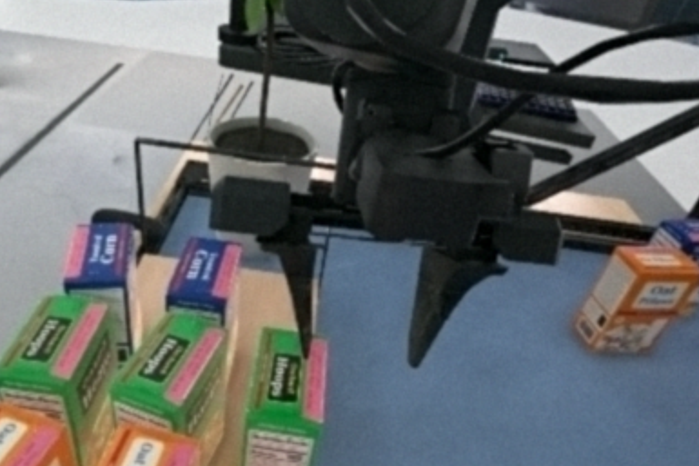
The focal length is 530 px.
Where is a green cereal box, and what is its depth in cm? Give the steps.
Pixel: (278, 412)
Opposite edges: (245, 423), (321, 434)
Size in the image = √((321 - 245)² + (434 - 423)²) = 77 px
Real size ≈ 4.3 cm
Distance from the camera = focal length × real size / size in the image = 530 × 4.3 / 77 = 29.6 cm
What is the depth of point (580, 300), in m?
0.680
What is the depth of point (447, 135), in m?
0.262
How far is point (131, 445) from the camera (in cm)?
27.7
